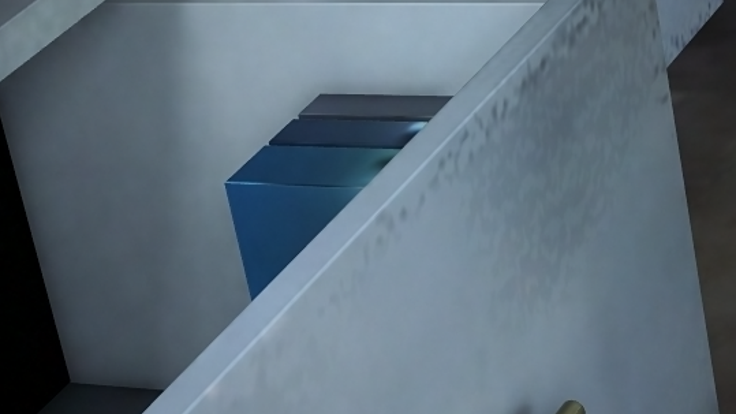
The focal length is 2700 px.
(1) Relative to the camera, is point (575,280) nearer than point (14,146)?
Solution: yes
(2) what depth is point (197,332) at
Measure in metres. Round it.
Solution: Point (197,332) appears at a camera distance of 1.4 m.
(3) Point (729,306) — depth (metres)? Round it.
Solution: From where the picture was taken, point (729,306) is about 1.7 m away.
(4) Depth to point (247,312), please. Measure in metres. Round it.
Solution: The camera is separated from point (247,312) by 0.9 m.
(5) Depth-wise, point (538,280) or point (720,70): which comes first?
Solution: For point (538,280) versus point (720,70), closer to the camera is point (538,280).
